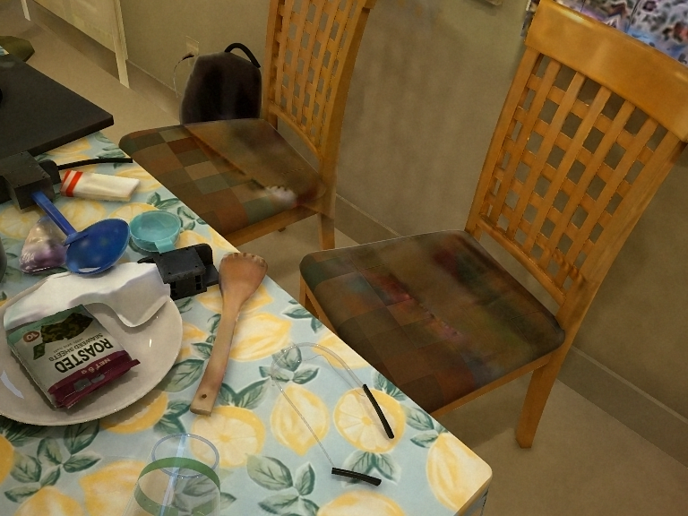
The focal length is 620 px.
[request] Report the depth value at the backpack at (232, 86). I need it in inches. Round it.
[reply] 69
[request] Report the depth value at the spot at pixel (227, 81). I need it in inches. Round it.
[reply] 70
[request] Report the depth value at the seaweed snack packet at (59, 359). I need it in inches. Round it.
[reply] 26
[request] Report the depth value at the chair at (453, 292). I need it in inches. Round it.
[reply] 50
